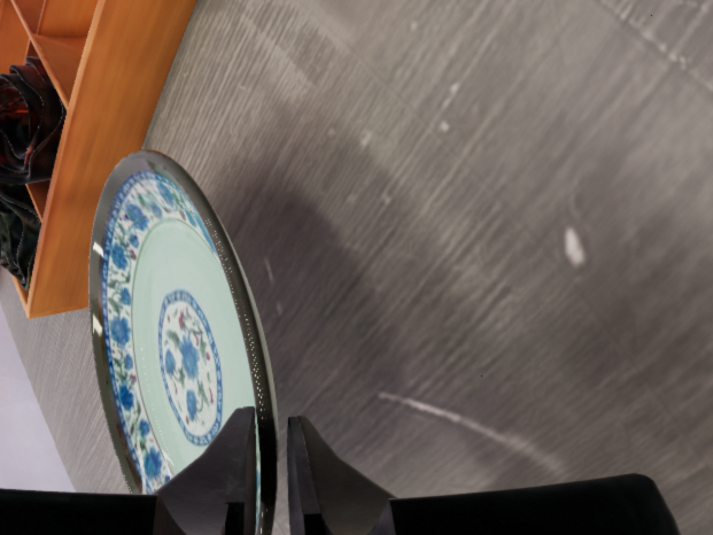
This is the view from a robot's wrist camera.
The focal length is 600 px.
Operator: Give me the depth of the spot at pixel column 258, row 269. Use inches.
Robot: It's about 10.6 inches away.
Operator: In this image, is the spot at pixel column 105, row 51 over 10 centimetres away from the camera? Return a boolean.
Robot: True
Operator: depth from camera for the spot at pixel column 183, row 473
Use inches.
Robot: It's 3.7 inches away.
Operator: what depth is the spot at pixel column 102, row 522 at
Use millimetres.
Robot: It's 32 millimetres away.
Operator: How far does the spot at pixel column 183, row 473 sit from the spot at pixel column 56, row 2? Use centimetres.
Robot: About 32.3 centimetres, straight-line.
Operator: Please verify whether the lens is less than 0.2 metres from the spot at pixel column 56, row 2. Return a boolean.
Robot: False
